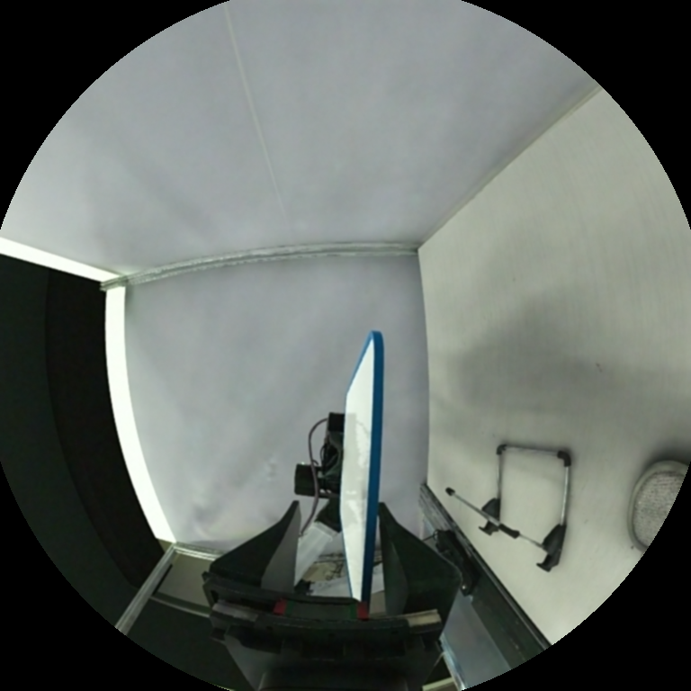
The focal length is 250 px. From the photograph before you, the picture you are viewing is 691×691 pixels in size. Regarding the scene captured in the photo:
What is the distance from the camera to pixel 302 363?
68.9cm

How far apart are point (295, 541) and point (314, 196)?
493 mm

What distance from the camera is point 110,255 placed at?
0.437 metres

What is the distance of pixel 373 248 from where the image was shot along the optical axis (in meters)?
0.671

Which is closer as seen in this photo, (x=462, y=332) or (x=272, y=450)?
(x=462, y=332)

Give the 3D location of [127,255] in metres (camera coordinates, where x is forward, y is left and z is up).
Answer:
(0.475, 0.601, 0.247)

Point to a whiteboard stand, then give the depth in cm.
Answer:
[491, 525], 30.3 cm

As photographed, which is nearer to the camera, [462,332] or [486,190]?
[486,190]

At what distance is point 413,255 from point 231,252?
0.532m

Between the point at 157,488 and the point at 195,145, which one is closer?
the point at 195,145

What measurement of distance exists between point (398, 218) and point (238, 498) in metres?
0.944

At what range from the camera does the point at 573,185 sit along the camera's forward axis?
153 mm

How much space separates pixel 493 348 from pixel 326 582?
1.957 ft

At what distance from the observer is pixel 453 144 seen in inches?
10.04

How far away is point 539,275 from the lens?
9.75 inches

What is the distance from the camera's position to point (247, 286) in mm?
671

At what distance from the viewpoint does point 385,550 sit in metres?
0.103

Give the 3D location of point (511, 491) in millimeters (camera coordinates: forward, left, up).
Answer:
(293, -267, -235)
